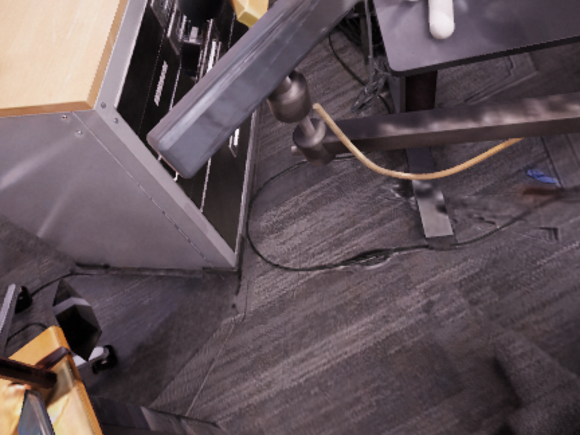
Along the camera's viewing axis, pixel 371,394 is 124 centimeters out.
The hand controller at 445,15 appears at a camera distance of 67 centimeters.
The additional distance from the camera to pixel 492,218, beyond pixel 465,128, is 100 centimeters.
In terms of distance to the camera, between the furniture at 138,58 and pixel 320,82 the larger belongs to pixel 320,82.
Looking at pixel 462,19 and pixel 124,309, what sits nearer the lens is pixel 462,19.
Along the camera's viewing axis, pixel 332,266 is 137 centimeters out.
